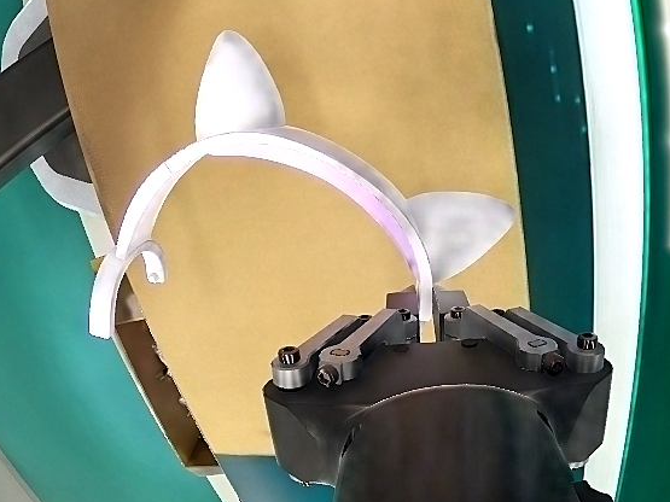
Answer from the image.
Of the surface at (38,354) and the white cat ear headband at (236,74), which has the smaller depth?
Options: the white cat ear headband at (236,74) | the surface at (38,354)

the white cat ear headband at (236,74)

Measured from the camera, is the surface at (191,190) farther than the surface at (249,19)?
Options: Yes | No

Yes

How far is the white cat ear headband at (236,74) from the surface at (191,190)?
Options: 42 millimeters | 92 millimeters | 63 millimeters | 137 millimeters

137 millimeters

What depth does the camera see the surface at (371,158) at?
Options: 432 millimeters | 650 millimeters | 287 millimeters | 191 millimeters

287 millimeters

Give me the difference in range between the surface at (268,351) and the surface at (432,401), the first being farther.
Options: 415 millimeters | 276 millimeters | 183 millimeters

276 millimeters

Depth estimate for the surface at (318,97), please.
Options: 277 millimeters | 188 millimeters

277 millimeters

